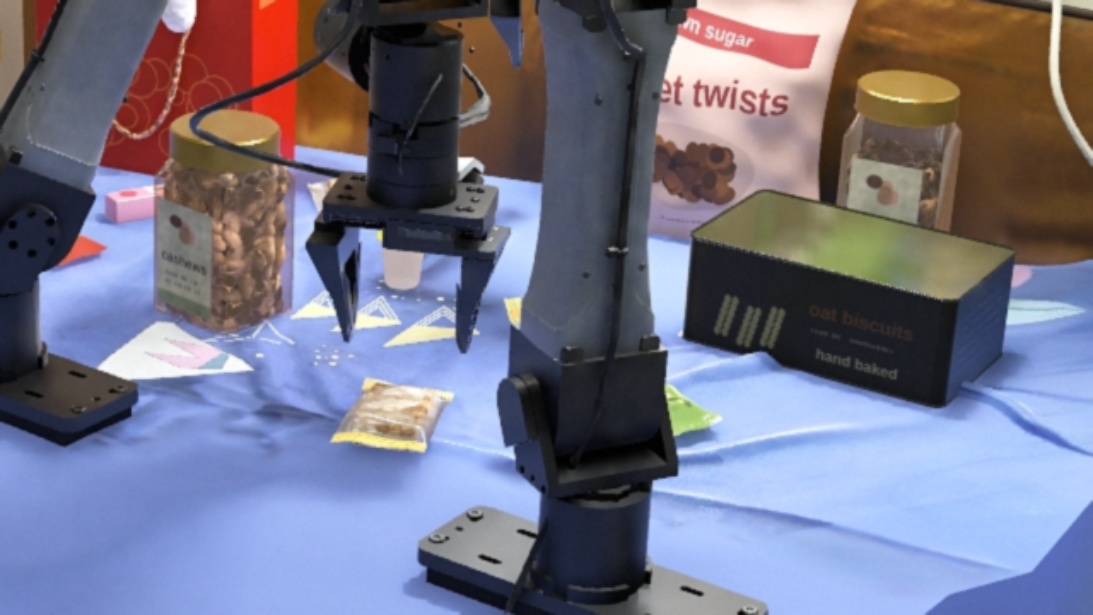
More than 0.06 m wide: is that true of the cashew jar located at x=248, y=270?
yes

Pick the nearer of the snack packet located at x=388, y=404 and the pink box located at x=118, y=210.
the snack packet

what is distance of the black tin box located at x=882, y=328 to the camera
approximately 1.73 m

